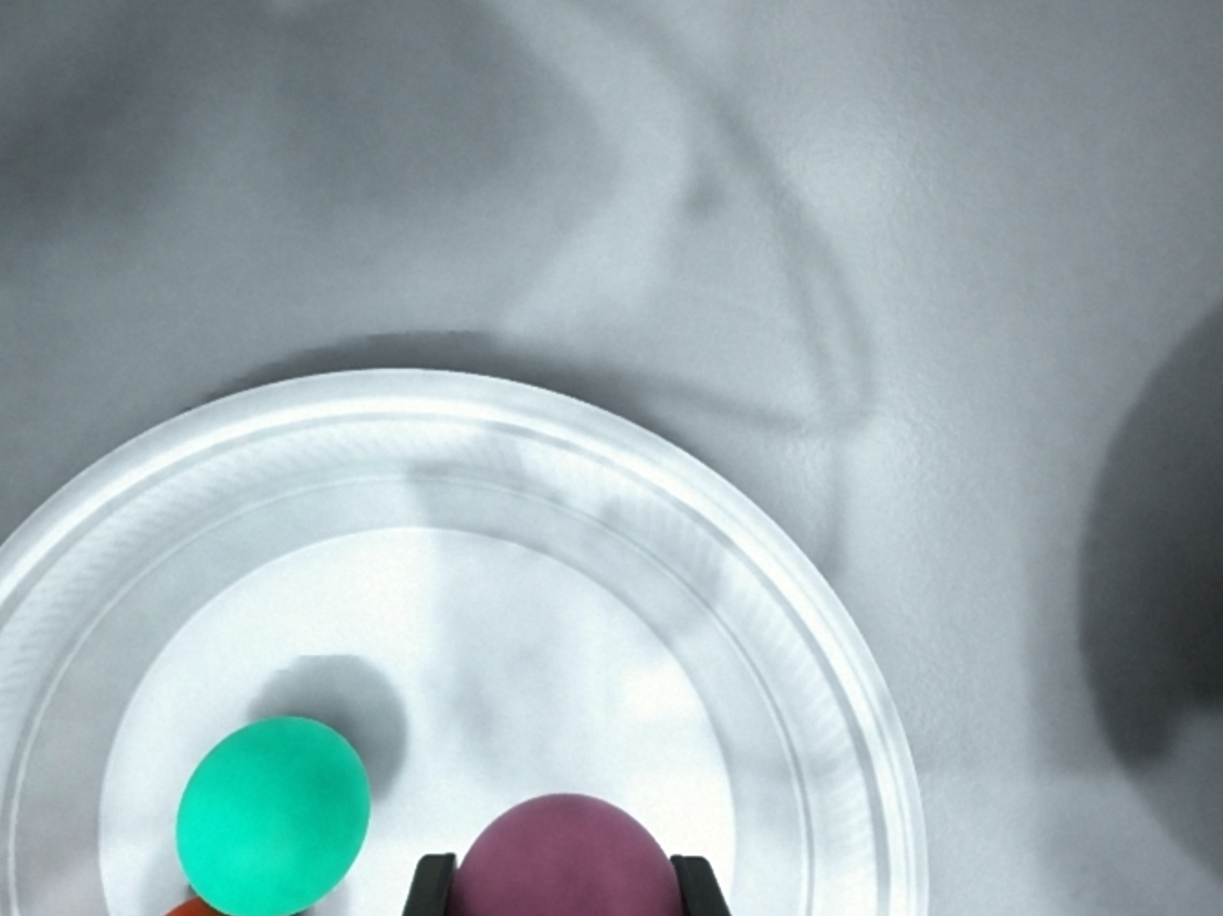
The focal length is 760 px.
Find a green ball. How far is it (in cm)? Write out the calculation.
Position in the image: (292, 805)
Edges: (208, 753), (337, 882)
Span in the image = sqrt((337 - 208)^2 + (882 - 753)^2) = 182 px
Real span: about 3.8 cm
Distance = focal length * real span / span in the image = 760 * 3.8 / 182 = 15.9 cm
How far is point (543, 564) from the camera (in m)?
0.18
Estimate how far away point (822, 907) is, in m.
0.17
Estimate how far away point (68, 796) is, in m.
0.18
